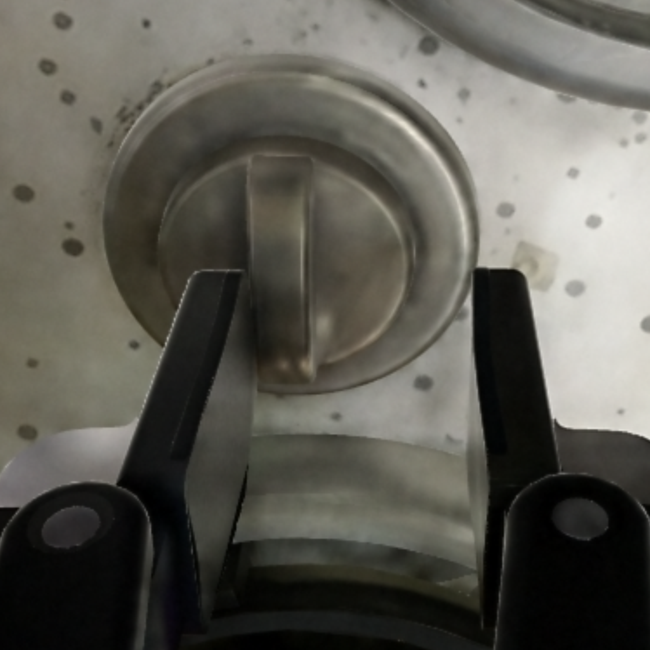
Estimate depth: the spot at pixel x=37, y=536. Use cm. 8.7 centimeters
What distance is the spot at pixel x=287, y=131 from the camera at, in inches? 5.4 inches
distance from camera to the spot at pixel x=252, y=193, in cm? 13.0 centimeters
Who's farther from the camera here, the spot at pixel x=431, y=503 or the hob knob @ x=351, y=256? The spot at pixel x=431, y=503
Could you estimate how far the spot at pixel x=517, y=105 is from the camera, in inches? 5.4 inches
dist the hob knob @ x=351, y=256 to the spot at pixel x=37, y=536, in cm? 6.4 centimeters
